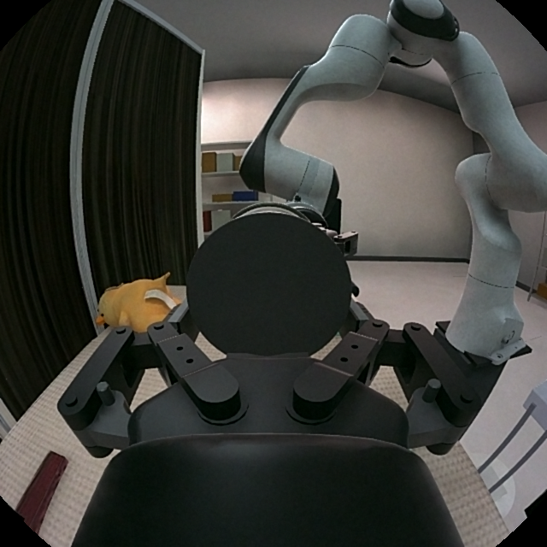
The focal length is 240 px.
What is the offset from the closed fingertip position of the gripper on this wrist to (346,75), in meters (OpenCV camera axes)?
(0.121, -0.339, 0.132)

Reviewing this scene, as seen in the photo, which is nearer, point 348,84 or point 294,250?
point 294,250

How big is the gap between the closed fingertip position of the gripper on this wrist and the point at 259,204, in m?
0.09

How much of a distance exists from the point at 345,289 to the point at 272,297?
0.121 feet

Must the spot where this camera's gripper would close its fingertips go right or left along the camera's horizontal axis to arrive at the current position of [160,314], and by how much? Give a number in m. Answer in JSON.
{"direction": "left", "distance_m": 0.208}

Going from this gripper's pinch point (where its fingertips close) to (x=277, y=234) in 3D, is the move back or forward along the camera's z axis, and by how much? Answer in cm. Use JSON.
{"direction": "back", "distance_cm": 4.5}

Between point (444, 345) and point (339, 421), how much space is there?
505mm

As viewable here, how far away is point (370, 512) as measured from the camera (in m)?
0.02

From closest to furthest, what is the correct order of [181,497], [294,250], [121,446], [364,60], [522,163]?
[181,497] < [121,446] < [294,250] < [522,163] < [364,60]

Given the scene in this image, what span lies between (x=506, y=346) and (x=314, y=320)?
1.692 ft

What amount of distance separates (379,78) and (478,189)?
267mm

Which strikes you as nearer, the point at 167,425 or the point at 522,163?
the point at 167,425

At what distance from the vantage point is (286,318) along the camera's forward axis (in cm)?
12.2

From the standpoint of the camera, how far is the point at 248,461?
2.3 centimetres

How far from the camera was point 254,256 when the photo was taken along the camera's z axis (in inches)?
4.41

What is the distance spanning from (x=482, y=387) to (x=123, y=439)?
23.68 inches

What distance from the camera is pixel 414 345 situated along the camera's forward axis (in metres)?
0.09

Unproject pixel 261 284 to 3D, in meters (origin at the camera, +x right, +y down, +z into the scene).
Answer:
(-0.006, 0.005, 0.116)

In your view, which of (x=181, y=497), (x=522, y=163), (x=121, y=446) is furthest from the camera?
(x=522, y=163)

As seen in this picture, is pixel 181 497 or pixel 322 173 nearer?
pixel 181 497

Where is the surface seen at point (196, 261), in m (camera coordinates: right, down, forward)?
(-0.037, -0.006, 0.112)

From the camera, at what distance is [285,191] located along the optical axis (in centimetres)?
40.0

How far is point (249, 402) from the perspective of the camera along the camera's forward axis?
0.06 m

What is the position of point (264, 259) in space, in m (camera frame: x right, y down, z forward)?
(-0.004, -0.007, 0.112)

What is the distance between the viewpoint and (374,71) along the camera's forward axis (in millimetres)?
278

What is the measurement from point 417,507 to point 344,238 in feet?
0.75

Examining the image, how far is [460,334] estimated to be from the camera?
0.37m
